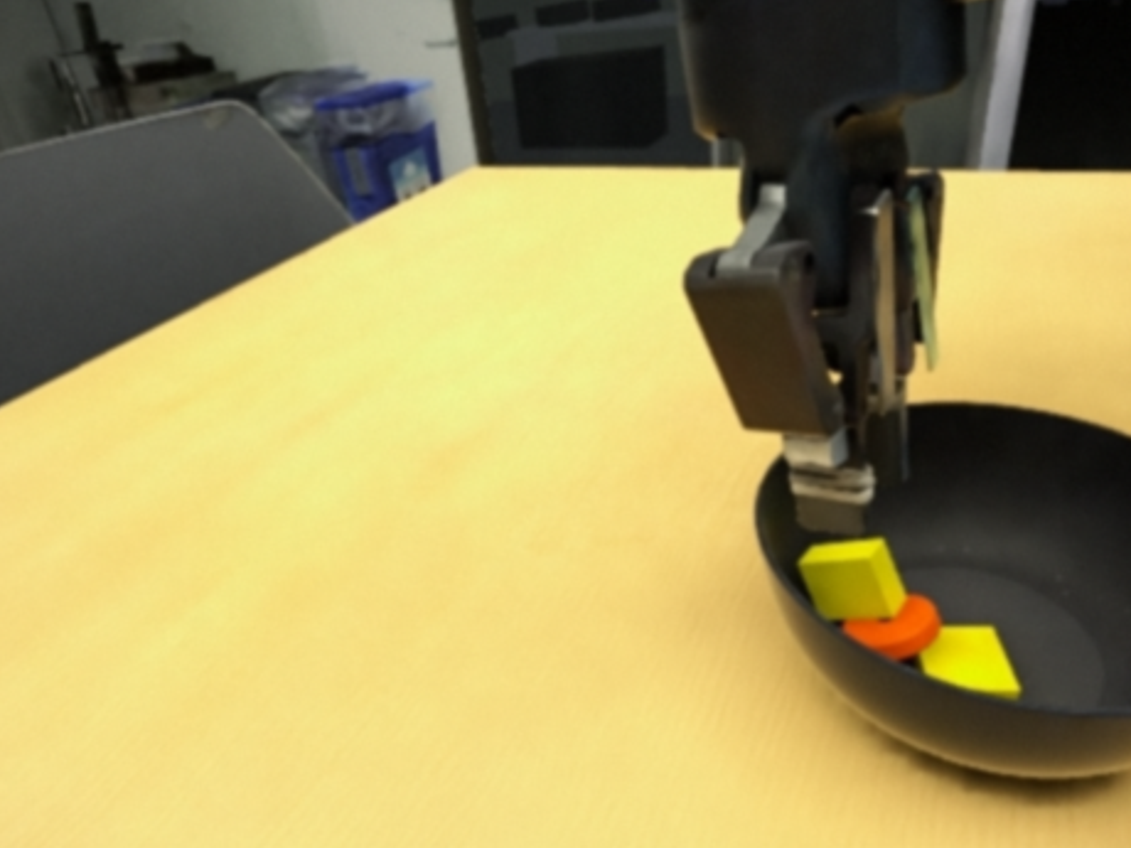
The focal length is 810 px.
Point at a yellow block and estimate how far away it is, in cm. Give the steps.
Position in the image: (832, 576)
Opposite edges: (806, 586), (896, 577)
Apparent size = sqrt((896 - 806)^2 + (586 - 577)^2) = 90 px
True size ≈ 3.5 cm
Depth = focal length * true size / apparent size = 810 * 3.5 / 90 = 31.5 cm
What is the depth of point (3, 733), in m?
0.341
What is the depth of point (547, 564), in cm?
39.8
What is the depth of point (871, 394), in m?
0.274
